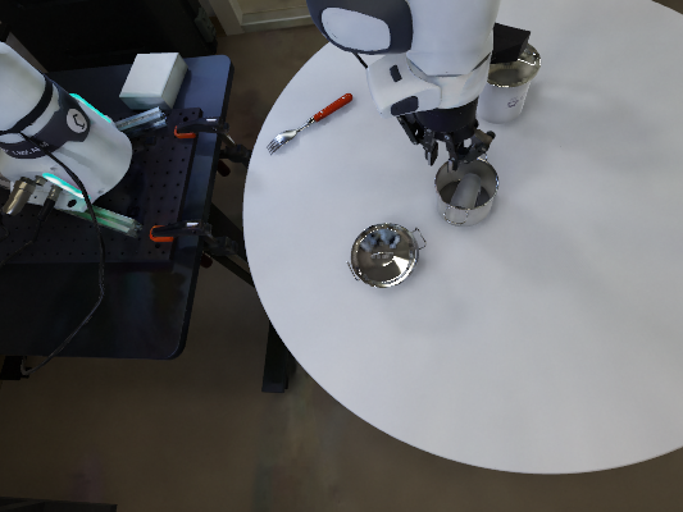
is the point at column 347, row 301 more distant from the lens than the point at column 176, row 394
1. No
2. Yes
1.
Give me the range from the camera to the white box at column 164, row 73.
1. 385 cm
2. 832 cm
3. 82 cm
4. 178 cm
3.
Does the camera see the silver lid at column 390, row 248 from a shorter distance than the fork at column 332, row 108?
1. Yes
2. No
1.
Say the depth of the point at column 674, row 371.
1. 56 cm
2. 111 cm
1.
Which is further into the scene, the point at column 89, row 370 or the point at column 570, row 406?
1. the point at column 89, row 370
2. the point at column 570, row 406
1.
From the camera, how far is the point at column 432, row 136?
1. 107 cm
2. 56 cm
2.
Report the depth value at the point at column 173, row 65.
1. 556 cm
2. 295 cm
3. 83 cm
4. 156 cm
3.
